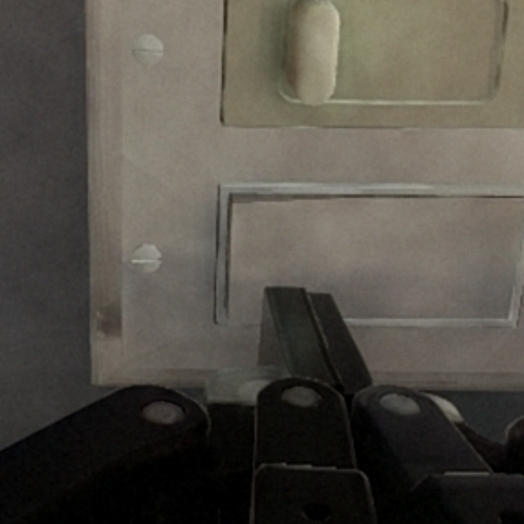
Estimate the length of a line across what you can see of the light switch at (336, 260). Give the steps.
True span ~ 6.3 cm
Edge pixels: (227, 259), (516, 262)
Span in pixels = sqrt((516 - 227)**2 + (262 - 259)**2) = 289 px
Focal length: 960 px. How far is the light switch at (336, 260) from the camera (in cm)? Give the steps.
Depth = focal length * true span / span in pixels = 960 * 6.3 / 289 = 20.9 cm
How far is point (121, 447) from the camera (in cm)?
11.1
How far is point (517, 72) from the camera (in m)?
0.193
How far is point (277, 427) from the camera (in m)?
0.117
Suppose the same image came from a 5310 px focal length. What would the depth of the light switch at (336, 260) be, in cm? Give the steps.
Depth = focal length * true span / span in pixels = 5310 * 6.3 / 289 = 115.8 cm
